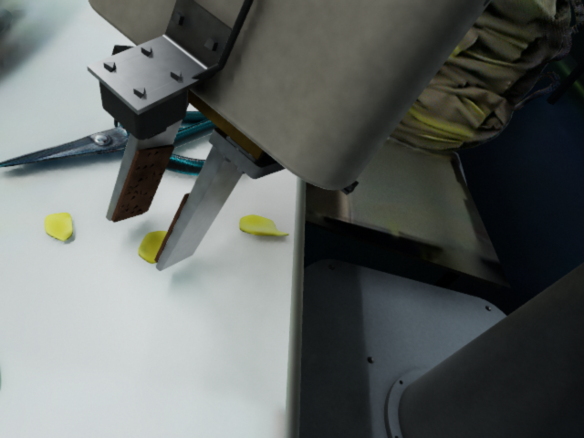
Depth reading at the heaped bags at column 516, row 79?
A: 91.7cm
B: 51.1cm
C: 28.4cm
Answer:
A
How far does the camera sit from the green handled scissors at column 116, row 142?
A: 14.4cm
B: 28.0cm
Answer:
B
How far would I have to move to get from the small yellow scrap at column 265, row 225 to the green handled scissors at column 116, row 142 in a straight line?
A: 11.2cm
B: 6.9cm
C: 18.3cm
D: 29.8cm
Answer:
A
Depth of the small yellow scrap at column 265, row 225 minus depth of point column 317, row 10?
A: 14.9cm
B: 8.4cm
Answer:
A
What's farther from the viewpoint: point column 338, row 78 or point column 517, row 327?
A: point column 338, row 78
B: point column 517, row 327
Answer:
B
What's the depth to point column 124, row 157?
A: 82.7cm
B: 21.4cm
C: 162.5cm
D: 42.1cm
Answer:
B
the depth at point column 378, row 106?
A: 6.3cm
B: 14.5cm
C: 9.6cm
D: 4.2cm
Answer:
B
